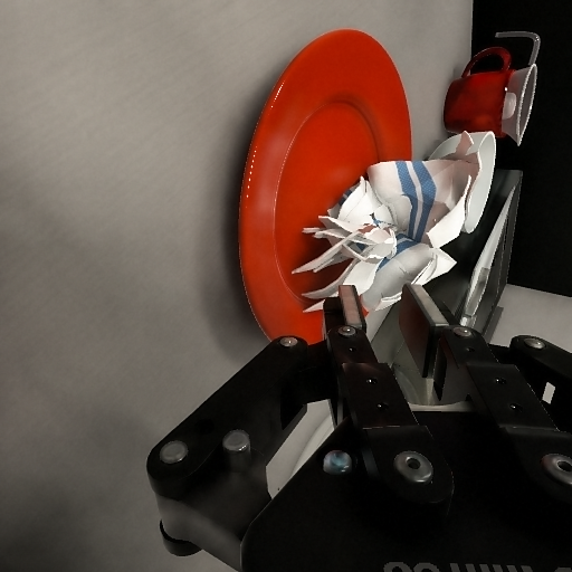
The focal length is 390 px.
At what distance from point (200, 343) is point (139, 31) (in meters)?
0.186

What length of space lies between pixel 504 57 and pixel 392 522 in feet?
1.945

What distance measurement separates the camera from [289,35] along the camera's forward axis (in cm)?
27.3

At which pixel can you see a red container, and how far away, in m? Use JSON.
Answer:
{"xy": [474, 106], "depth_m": 0.514}

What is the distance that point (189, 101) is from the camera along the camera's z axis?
0.222m

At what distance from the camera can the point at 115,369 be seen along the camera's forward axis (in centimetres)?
22.6

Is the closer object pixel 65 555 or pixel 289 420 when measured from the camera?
pixel 289 420

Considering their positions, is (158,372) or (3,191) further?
(158,372)

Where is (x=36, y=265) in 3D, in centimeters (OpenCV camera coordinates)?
(-11.5, -0.9, 17.9)

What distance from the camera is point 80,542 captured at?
23.5cm

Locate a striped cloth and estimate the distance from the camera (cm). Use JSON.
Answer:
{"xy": [375, 218], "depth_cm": 34.7}

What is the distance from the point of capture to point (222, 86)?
9.38 inches

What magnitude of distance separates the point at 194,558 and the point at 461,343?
33.0cm

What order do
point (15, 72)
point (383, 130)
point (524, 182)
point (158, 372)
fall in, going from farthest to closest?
point (524, 182) > point (383, 130) > point (158, 372) > point (15, 72)

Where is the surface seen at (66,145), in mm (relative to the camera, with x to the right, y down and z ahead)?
(-100, -64, 177)

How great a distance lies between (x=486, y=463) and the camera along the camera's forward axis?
0.261ft

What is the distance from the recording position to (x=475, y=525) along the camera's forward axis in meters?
0.067

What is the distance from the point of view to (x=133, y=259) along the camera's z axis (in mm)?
218

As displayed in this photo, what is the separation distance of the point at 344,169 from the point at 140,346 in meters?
0.223
